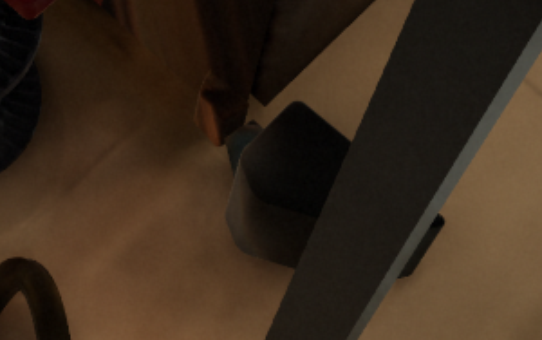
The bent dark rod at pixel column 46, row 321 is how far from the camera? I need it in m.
1.20
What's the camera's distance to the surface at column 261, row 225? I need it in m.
1.23
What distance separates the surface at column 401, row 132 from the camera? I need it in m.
0.74
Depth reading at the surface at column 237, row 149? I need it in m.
1.28
